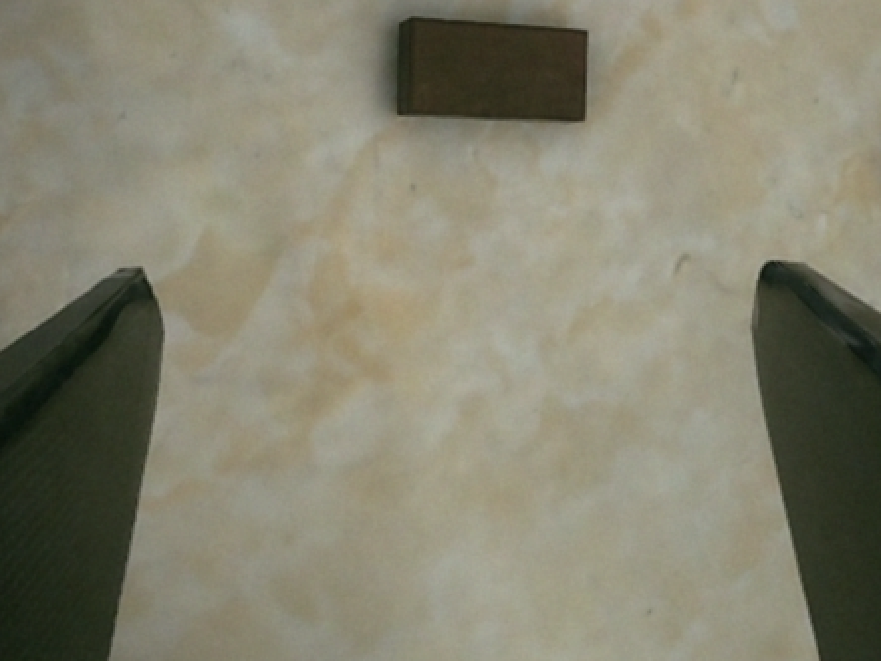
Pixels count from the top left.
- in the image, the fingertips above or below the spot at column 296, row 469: above
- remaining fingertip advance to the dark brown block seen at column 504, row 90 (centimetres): 16.9
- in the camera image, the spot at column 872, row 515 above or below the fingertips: below
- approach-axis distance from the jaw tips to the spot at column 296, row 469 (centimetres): 7.3
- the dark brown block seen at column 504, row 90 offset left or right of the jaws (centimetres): 1.8 to the right
